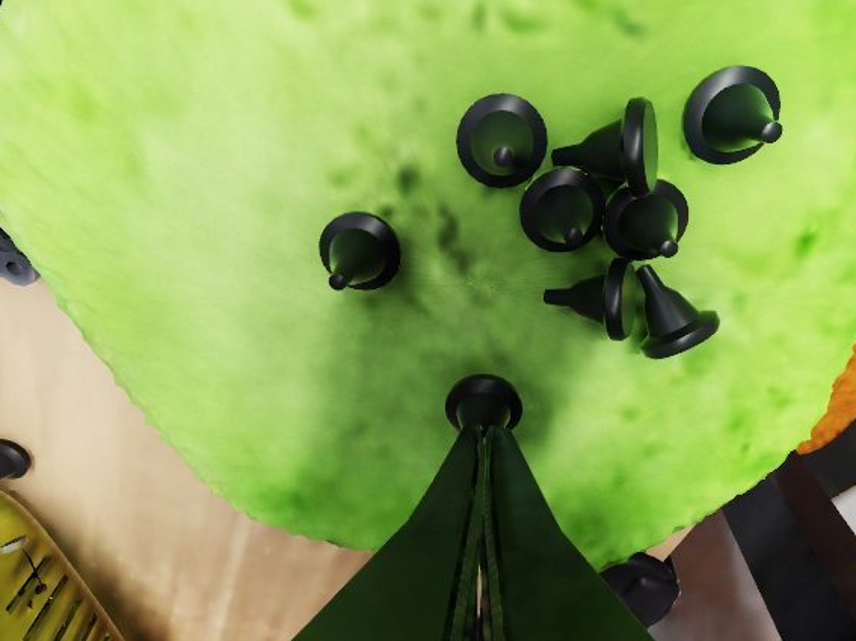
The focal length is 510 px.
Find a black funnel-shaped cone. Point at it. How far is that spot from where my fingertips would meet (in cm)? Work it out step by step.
Where the fingertips would meet: at (481, 458), depth ≈ 9.7 cm
Black funnel-shaped cone: at (494, 147), depth ≈ 7.7 cm
Ahead = object depth − fingertip depth = 7.7 − 9.7 = -2.0 cm
Right of the fingertips ≈ 0.2 cm
Down from the fingertips ≈ -5.2 cm
Total distance = √(ahead² + right² + down²) = √((-2.0)² + 0.2² + (-5.2)²) = 5.6 cm
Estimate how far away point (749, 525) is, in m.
0.299
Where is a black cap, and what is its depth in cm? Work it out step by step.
Pixel: (491, 389)
Opposite edges: (445, 406), (522, 406)
Span in the image = 522 − 445 = 77 px
Actual span ≈ 1.5 cm
Depth = focal length × actual span ÷ span in the image = 510 × 1.5 ÷ 77 = 9.9 cm
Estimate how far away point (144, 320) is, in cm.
10.9
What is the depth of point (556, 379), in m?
0.114
